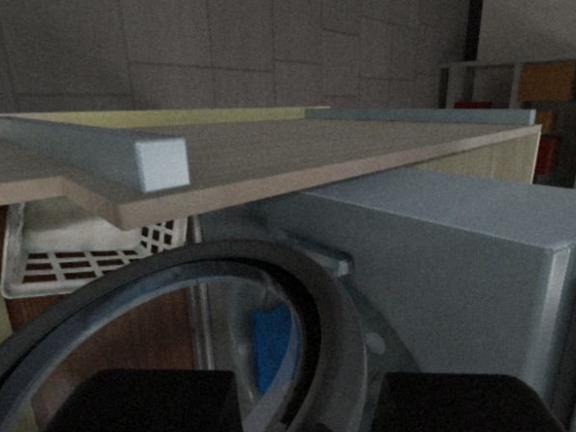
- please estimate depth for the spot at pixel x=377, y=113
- Roughly 0.609 m.
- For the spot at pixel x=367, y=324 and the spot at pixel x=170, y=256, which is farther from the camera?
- The spot at pixel x=367, y=324 lies farther out.
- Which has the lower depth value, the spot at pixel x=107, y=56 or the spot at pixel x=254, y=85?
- The spot at pixel x=107, y=56 is closer to the camera.
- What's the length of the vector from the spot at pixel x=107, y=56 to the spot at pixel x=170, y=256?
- My estimate is 1.074 m.
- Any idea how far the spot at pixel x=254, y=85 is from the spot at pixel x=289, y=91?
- 0.199 m or so.
